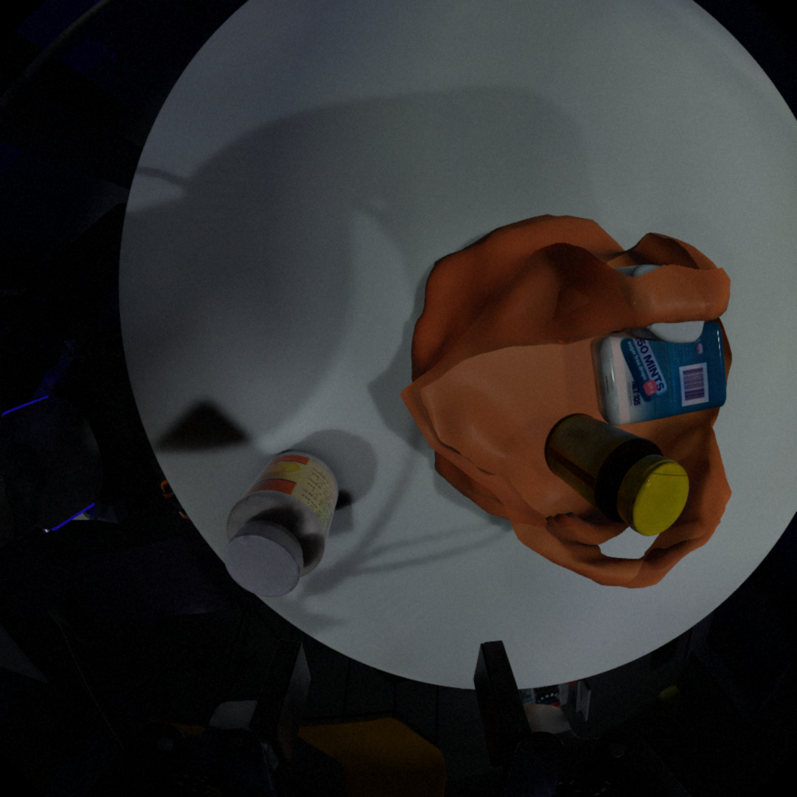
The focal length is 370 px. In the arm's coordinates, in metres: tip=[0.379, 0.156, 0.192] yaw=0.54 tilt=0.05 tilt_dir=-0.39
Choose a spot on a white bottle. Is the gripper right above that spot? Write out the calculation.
White bottle: pixel (304, 479)
Spot straight below the gripper: (388, 477)
Error right in the picture ≈ -0.049 m
Error up in the picture ≈ 0.016 m
Picture right, in the arm's axes = (cos(yaw), sin(yaw)) = (cos(0.54), sin(0.54)) = (0.858, 0.514)
Picture up, in the arm's axes = (-sin(yaw), cos(yaw)) = (-0.514, 0.858)
Move = error right × picture right + error up × picture up = -0.049 × (0.858, 0.514) + 0.016 × (-0.514, 0.858) = (-0.050, -0.011) m
Goal = tip + move = (0.379, 0.156) + (-0.050, -0.011) = (0.329, 0.145) m
Length of the move = √((-0.050)² + (-0.011)²) = 0.051 m
Lined up (within 0.02 m)? 0.051 ≥ 0.02, so no
